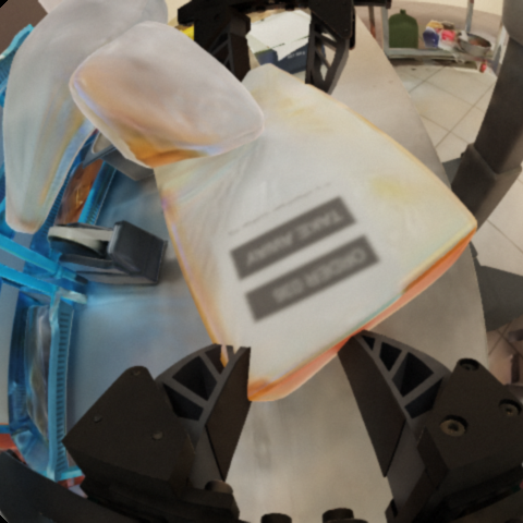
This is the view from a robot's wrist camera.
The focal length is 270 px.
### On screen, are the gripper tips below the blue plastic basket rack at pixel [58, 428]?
no

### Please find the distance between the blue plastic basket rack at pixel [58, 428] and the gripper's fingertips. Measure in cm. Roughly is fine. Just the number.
40

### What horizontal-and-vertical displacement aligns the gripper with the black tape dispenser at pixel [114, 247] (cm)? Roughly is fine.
left: 19, then up: 2

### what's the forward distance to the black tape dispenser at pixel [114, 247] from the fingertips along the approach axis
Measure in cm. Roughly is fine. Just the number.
12

